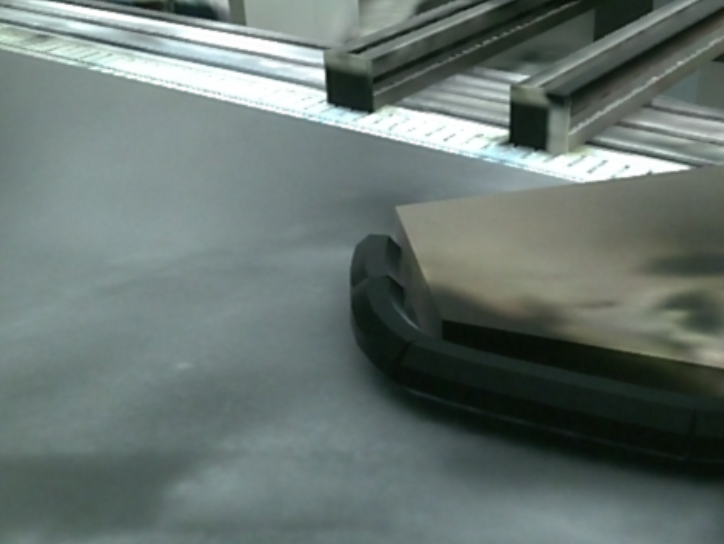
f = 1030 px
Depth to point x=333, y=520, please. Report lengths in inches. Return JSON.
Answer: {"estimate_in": 10.4}
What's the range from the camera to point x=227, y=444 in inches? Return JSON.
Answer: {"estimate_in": 11.6}
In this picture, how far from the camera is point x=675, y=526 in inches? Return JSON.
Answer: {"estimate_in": 10.0}
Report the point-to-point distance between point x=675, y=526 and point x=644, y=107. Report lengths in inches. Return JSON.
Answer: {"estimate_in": 13.4}
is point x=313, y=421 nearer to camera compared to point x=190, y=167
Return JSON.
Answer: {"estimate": true}
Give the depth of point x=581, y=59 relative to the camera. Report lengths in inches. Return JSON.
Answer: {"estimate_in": 20.2}
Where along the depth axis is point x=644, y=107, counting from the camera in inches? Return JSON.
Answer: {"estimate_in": 21.7}
